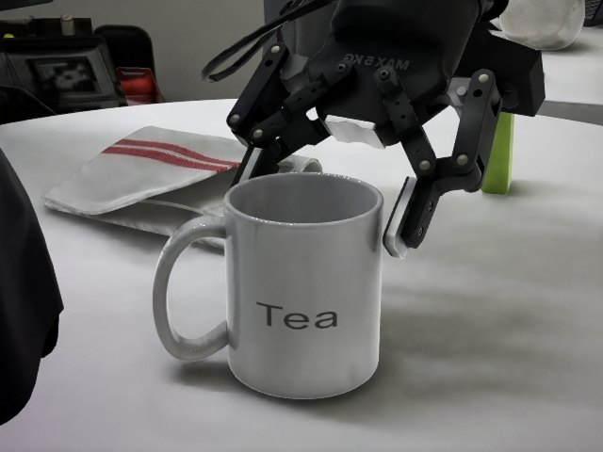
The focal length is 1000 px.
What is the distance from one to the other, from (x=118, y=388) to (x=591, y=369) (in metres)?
0.253

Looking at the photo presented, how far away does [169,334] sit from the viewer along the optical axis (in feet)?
1.714

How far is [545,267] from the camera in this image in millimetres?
666

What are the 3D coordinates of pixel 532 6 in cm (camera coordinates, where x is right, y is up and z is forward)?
(30.9, 29.4, 133.0)

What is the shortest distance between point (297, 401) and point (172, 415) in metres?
0.063

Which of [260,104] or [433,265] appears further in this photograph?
[433,265]

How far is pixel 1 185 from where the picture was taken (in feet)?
0.996

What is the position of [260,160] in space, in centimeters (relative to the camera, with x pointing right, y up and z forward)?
(-2.2, 3.5, 54.0)

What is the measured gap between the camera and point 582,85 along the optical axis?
1172mm

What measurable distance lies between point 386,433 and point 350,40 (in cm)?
21.5

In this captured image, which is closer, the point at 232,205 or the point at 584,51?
the point at 232,205

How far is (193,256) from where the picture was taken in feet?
2.239

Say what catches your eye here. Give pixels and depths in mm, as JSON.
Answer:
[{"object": "white mug", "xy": [325, 283], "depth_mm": 482}]

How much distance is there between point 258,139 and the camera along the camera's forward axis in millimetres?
544

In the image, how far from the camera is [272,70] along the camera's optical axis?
22.13 inches

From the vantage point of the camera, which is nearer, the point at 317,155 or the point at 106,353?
the point at 106,353

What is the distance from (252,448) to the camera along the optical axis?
1.535ft

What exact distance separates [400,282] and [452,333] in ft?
0.244
